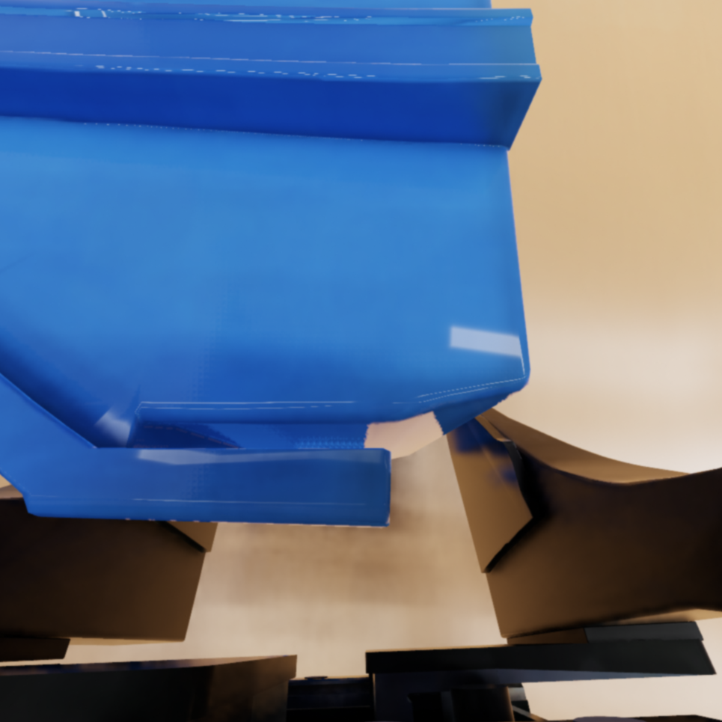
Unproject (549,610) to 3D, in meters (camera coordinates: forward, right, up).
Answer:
(0.078, 0.039, -0.052)

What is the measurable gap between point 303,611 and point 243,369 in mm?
156

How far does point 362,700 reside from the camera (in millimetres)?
87

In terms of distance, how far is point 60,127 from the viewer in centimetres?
6.3

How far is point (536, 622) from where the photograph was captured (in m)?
0.08

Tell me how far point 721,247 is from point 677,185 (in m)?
0.05

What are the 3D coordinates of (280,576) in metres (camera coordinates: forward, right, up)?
(0.168, -0.036, -0.097)

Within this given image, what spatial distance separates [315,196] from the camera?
0.06 metres

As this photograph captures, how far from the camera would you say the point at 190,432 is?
2.56 inches

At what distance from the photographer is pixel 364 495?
3.5 cm

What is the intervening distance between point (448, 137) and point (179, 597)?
128 mm

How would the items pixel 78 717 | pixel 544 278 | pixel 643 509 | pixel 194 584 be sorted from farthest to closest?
pixel 544 278 → pixel 194 584 → pixel 643 509 → pixel 78 717

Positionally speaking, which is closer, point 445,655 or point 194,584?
point 445,655

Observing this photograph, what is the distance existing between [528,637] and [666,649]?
3.4cm

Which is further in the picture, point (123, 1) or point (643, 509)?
point (123, 1)

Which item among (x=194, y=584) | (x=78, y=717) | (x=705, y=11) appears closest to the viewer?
(x=78, y=717)

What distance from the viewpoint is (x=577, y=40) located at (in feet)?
0.89

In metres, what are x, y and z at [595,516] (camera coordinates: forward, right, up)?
(0.061, 0.038, -0.026)

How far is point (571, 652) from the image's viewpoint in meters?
0.07

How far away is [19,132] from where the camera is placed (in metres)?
0.06

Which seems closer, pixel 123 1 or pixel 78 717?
pixel 78 717

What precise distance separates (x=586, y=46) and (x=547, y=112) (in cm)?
7.1

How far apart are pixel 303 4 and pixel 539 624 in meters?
0.14
